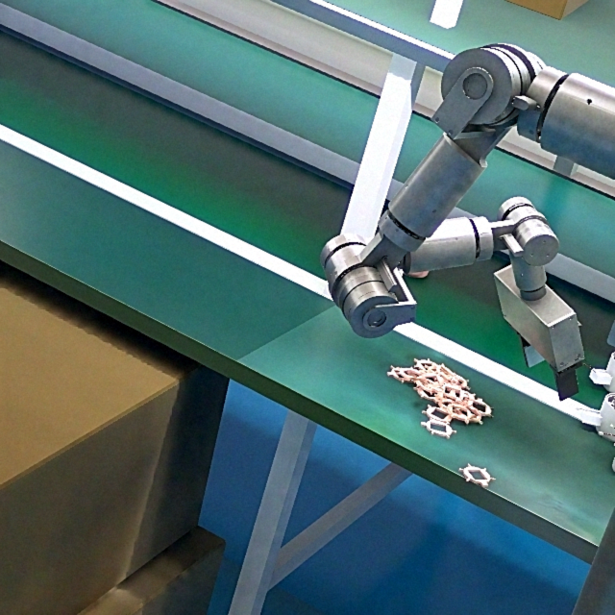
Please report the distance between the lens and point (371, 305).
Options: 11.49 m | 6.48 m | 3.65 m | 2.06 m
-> 2.06 m
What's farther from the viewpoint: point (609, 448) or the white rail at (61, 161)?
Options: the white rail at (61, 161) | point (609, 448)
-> the white rail at (61, 161)
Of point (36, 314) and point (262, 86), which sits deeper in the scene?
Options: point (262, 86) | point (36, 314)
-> point (262, 86)
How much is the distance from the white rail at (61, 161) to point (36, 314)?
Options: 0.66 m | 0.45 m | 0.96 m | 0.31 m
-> 0.45 m
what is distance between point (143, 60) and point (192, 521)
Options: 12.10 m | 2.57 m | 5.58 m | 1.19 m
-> 1.19 m
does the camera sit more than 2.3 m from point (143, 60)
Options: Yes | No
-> Yes
